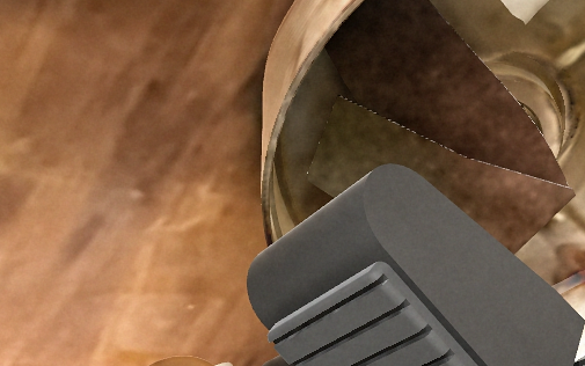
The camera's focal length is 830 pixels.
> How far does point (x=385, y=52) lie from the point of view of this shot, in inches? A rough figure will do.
I'd estimate 6 inches.
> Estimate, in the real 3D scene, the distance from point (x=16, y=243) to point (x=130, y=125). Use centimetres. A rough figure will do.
About 4 centimetres apart.
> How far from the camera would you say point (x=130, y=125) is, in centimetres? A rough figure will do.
Roughly 18 centimetres.
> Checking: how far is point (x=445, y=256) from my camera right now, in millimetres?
Roughly 88 millimetres.
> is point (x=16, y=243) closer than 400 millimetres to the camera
Yes.
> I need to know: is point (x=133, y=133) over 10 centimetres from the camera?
Yes.
